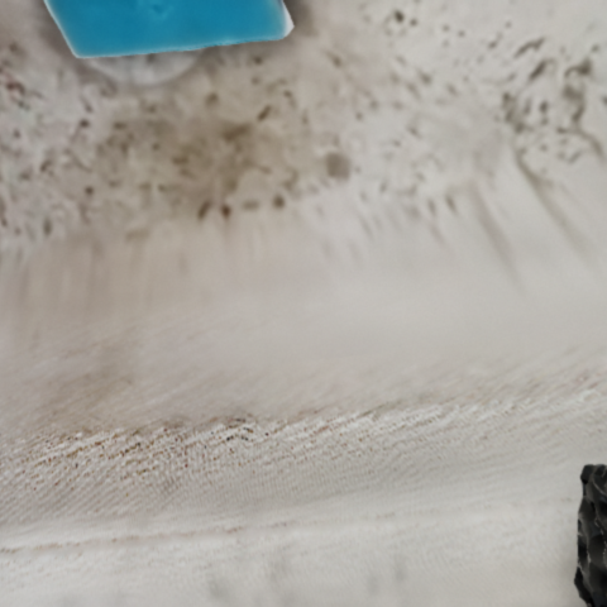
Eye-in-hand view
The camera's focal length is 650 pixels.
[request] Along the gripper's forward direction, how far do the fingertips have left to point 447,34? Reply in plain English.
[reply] Looks like 18.1 cm.
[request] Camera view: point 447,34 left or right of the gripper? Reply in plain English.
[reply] Right, as far as I can tell.
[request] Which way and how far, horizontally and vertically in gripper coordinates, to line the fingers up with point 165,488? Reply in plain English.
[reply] Go 1.9 cm left and 2.4 cm down.
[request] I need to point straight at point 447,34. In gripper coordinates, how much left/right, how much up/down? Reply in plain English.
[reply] You'd move 7.2 cm right and 5.3 cm up.
